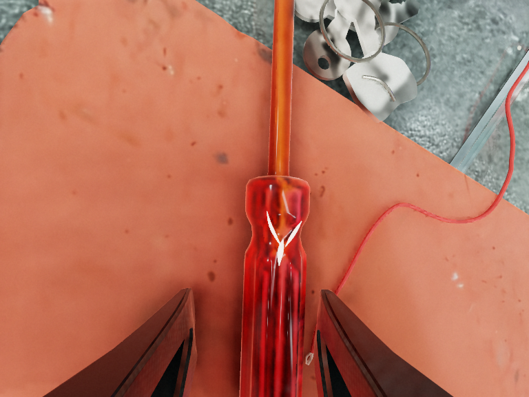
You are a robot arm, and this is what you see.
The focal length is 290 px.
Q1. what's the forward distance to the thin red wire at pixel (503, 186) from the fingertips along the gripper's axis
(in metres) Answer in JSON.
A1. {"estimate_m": 0.043}

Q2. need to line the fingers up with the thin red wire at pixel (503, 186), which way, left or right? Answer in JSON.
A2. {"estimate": "right"}

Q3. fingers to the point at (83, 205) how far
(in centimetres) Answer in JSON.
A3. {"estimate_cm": 6.5}

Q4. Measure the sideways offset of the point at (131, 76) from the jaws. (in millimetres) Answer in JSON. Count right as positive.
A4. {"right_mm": -41}

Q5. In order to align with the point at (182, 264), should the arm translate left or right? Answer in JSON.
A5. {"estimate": "left"}

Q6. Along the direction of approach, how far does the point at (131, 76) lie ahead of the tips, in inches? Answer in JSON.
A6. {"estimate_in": 1.4}

